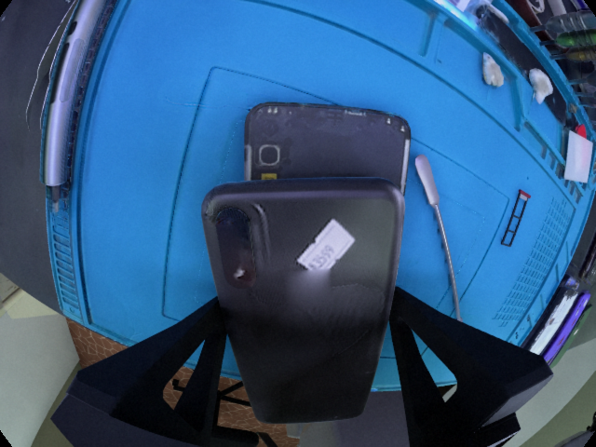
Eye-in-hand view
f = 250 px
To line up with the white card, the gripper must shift right.
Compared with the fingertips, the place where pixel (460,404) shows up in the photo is lower.
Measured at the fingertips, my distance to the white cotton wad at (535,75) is 19.4 cm.
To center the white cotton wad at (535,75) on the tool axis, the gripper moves 14.2 cm to the right and 12.7 cm up.
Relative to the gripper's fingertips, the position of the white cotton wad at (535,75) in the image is higher.
